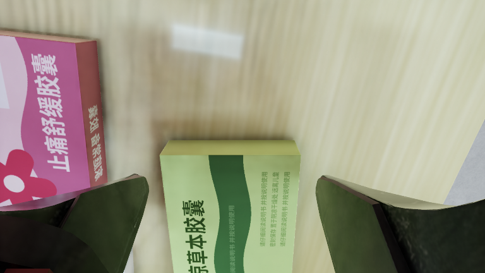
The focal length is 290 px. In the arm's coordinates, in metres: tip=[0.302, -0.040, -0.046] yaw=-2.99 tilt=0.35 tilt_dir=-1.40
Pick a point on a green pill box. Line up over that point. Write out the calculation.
Green pill box: pixel (259, 182)
Spot straight below the gripper: (230, 162)
Gap right in the image ~ 0.014 m
Gap up in the image ~ -0.011 m
Image right, in the arm's axes = (cos(yaw), sin(yaw)) = (cos(-2.99), sin(-2.99)) = (-0.989, -0.151)
Image up, in the arm's axes = (-sin(yaw), cos(yaw)) = (0.151, -0.989)
Move = gap right * image right + gap up * image up = 0.014 * (-0.989, -0.151) + (-0.011) * (0.151, -0.989) = (-0.016, 0.009) m
New position = tip + move = (0.302, -0.040) + (-0.016, 0.009) = (0.286, -0.031) m
Length of the move = sqrt((-0.016)**2 + 0.009**2) = 0.018 m
Lined up to begin with (within 0.02 m)? 0.018 < 0.02, so yes
